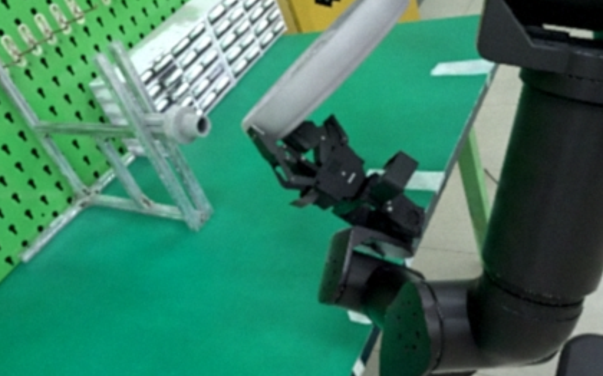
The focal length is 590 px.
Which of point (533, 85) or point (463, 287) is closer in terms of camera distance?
point (533, 85)

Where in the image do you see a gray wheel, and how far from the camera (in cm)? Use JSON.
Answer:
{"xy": [303, 98], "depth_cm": 70.3}

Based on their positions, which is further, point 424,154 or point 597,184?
point 424,154

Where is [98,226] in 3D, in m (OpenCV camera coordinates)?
(-0.465, 0.087, 1.347)

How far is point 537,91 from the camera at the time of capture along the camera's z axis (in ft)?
1.26

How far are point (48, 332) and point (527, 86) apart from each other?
100.9cm

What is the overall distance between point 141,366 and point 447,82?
86.5 centimetres

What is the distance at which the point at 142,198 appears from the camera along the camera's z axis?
4.249ft

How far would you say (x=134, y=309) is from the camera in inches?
42.49

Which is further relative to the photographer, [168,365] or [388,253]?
[168,365]

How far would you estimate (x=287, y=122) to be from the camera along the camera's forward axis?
73.1 cm

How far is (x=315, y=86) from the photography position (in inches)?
27.36

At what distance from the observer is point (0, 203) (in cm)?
129.2

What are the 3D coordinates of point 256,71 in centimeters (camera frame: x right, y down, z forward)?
(-13.2, -34.2, 172.4)

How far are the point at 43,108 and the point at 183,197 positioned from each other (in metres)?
0.47

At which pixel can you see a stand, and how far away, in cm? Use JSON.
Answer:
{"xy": [185, 132], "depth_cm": 100.6}

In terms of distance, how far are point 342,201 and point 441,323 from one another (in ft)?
1.01

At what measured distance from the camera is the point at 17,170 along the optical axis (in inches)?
52.02

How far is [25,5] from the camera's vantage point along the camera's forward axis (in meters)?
1.32
